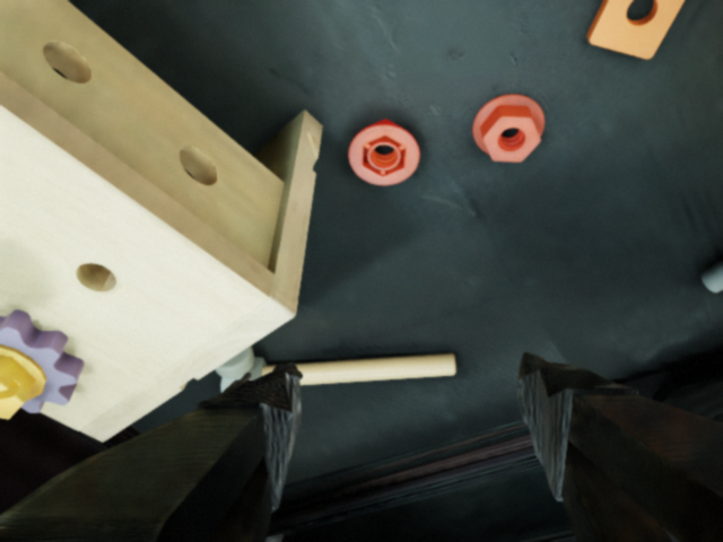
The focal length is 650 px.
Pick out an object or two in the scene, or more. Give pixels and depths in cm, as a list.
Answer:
- red round nut (399,159): 31.5 cm
- orange strip (635,42): 27.9 cm
- purple gear (53,363): 23.5 cm
- red toy fastener (503,107): 30.2 cm

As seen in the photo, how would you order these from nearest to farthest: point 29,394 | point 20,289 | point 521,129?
point 20,289 → point 29,394 → point 521,129

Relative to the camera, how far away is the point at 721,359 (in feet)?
1.328

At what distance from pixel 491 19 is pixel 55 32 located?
6.85 inches

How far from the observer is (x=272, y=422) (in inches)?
4.64

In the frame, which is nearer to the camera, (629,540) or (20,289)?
(629,540)

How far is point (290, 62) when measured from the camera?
0.975 feet

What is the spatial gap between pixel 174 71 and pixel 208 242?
13.0cm

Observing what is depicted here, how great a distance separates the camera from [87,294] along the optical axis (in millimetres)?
223

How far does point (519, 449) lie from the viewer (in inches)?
19.47

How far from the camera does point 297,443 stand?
51.3 centimetres

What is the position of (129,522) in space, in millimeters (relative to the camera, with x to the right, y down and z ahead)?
(-25, 28, 71)

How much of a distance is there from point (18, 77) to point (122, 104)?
0.036 meters

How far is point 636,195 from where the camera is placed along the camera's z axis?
1.116 ft

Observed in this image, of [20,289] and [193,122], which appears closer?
[20,289]

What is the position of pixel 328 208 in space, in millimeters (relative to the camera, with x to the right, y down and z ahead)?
(-18, -34, 353)

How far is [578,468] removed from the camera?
0.119m

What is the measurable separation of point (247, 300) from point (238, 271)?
12 mm
